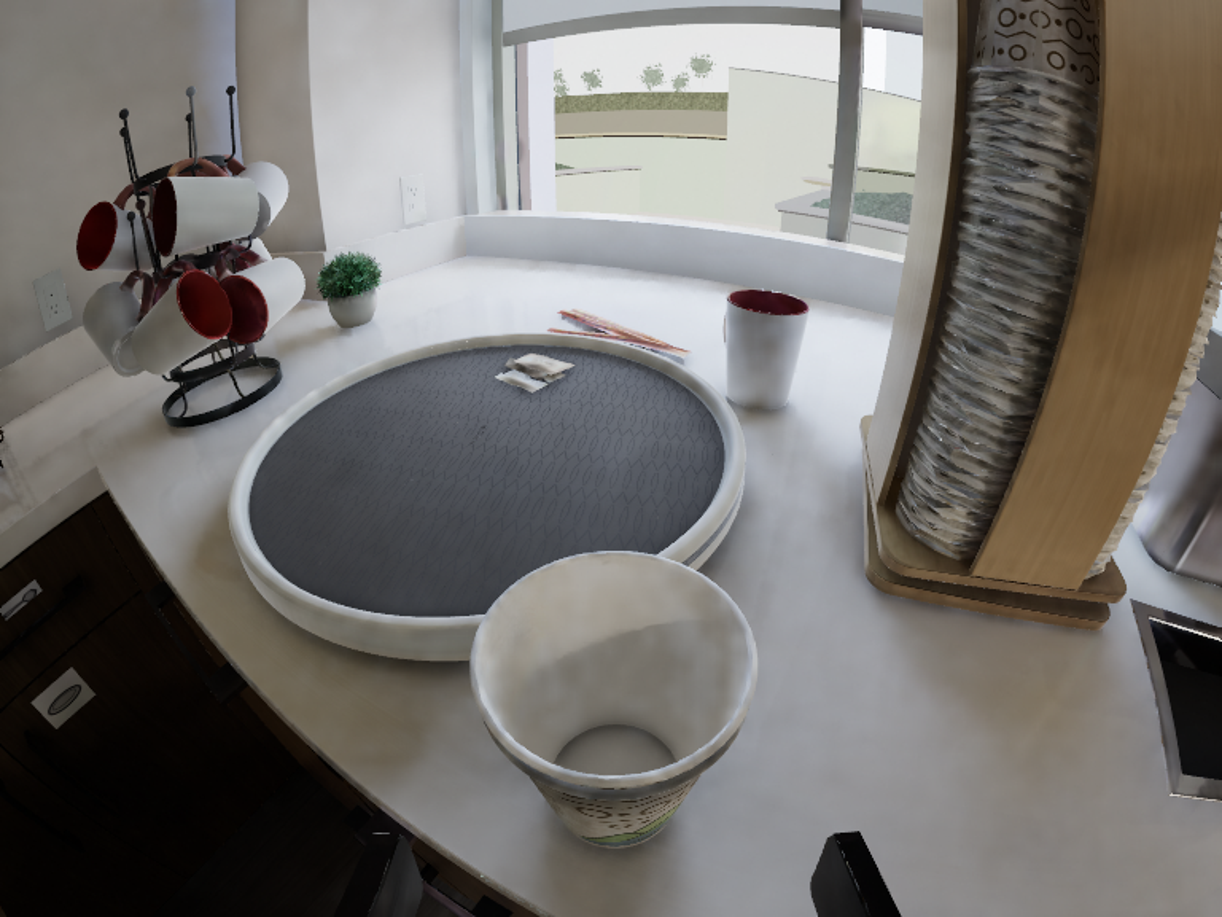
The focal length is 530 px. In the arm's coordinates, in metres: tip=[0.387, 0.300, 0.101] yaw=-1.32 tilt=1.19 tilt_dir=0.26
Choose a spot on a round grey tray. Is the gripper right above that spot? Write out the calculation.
Round grey tray: pixel (373, 556)
Going straight down, the gripper lands at: (612, 912)
Gap right in the image ≈ -0.159 m
Gap up in the image ≈ 0.199 m
Image right, in the arm's axes = (cos(yaw), sin(yaw)) = (cos(-1.32), sin(-1.32)) = (0.248, -0.969)
Image up, in the arm's axes = (-sin(yaw), cos(yaw)) = (0.969, 0.248)
Move = gap right × image right + gap up × image up = -0.159 × (0.248, -0.969) + 0.199 × (0.969, 0.248) = (0.153, 0.203) m
Target = tip + move = (0.387, 0.300) + (0.153, 0.203) = (0.540, 0.503) m
Distance to move = √(0.153² + 0.203²) = 0.254 m
Lined up (within 0.02 m)? 0.254 ≥ 0.02, so no
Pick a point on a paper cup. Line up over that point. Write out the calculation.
Paper cup: pixel (678, 686)
Going straight down, the gripper lands at: (612, 912)
Gap right in the image ≈ 0.026 m
Gap up in the image ≈ 0.083 m
Image right, in the arm's axes = (cos(yaw), sin(yaw)) = (cos(-1.32), sin(-1.32)) = (0.248, -0.969)
Image up, in the arm's axes = (-sin(yaw), cos(yaw)) = (0.969, 0.248)
Move = gap right × image right + gap up × image up = 0.026 × (0.248, -0.969) + 0.083 × (0.969, 0.248) = (0.087, -0.005) m
Target = tip + move = (0.387, 0.300) + (0.087, -0.005) = (0.474, 0.295) m
Distance to move = √(0.087² + (-0.005)²) = 0.087 m
Already lined up (within 0.02 m)? 0.087 ≥ 0.02, so no
